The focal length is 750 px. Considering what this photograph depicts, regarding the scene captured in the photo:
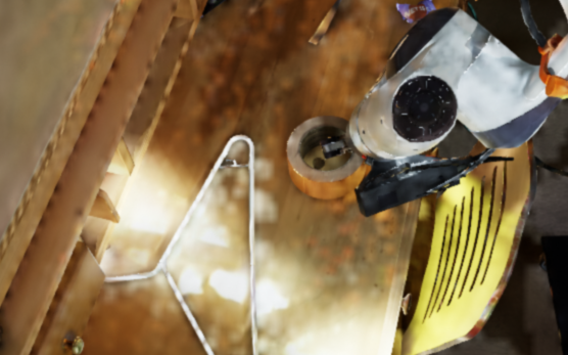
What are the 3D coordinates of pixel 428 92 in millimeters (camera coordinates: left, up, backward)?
(-148, 87, -770)

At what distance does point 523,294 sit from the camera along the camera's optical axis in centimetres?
177.7

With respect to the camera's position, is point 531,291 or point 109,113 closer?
point 109,113

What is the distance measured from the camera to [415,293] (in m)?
1.301

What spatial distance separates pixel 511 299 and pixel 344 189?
859 mm

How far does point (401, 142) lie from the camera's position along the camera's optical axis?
79.0cm

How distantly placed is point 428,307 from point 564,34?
1252 millimetres

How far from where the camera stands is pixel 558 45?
0.781 m

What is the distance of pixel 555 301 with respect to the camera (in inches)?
64.81

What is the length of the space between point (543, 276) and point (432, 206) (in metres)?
0.567

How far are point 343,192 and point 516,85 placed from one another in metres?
0.353

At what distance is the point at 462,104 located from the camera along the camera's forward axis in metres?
0.832

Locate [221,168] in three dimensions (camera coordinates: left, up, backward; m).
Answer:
(0.096, 0.014, -1.143)

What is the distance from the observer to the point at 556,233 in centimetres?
185.3

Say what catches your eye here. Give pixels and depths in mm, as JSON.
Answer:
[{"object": "purple snack wrapper", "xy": [416, 14], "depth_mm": 1261}, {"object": "white clothes hanger", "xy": [253, 309], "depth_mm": 1018}]

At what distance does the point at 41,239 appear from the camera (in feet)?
2.224

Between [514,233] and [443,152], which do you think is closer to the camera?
[514,233]

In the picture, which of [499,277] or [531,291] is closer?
[499,277]
